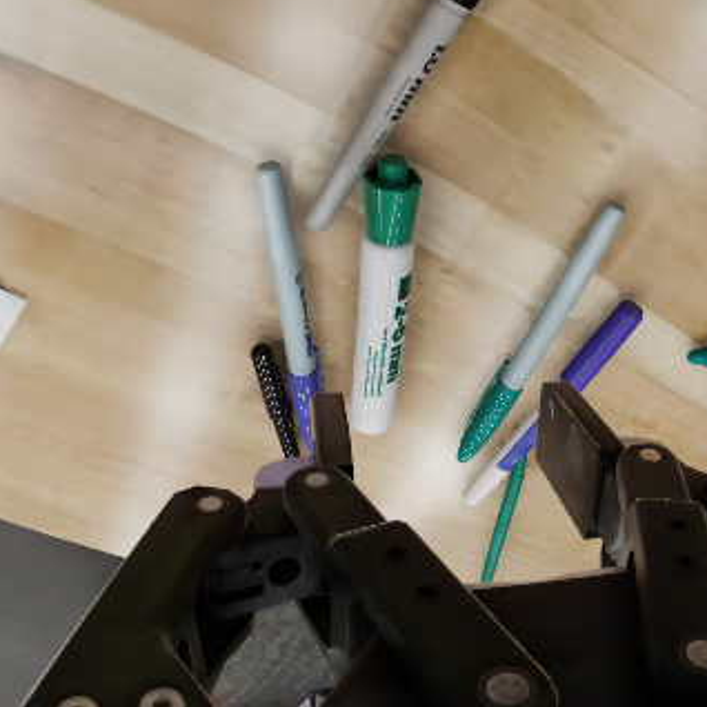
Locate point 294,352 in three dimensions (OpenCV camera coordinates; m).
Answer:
(-0.022, 0.000, 0.266)

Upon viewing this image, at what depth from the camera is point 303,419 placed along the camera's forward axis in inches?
11.42

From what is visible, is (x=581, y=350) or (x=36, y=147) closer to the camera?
(x=36, y=147)

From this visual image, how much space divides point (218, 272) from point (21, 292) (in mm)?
78

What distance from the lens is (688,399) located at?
32.0 cm

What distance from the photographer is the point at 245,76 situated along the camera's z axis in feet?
0.66

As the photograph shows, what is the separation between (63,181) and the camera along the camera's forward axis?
21.9 cm

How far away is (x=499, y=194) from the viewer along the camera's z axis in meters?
0.24

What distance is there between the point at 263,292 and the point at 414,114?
87 mm

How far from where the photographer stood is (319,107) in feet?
0.69

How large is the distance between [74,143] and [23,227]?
40 mm

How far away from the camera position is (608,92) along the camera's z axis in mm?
212

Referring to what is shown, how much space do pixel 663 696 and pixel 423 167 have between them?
188 millimetres

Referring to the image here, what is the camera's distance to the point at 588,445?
13.8cm

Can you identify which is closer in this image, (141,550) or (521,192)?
(141,550)

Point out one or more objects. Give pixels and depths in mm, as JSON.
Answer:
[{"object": "pen", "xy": [270, 181], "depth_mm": 217}]

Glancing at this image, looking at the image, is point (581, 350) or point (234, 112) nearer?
point (234, 112)

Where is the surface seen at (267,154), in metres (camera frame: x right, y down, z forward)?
(-0.027, -0.064, 0.221)
